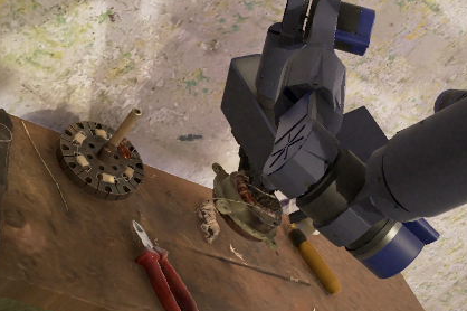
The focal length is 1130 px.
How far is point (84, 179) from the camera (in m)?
1.54
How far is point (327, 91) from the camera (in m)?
1.03
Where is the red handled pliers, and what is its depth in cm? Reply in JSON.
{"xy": [158, 276], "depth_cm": 149.3}
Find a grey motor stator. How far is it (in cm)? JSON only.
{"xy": [82, 147], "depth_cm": 157.4}
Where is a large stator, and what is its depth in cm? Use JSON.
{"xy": [250, 220], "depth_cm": 142.0}
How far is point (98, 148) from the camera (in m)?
1.59
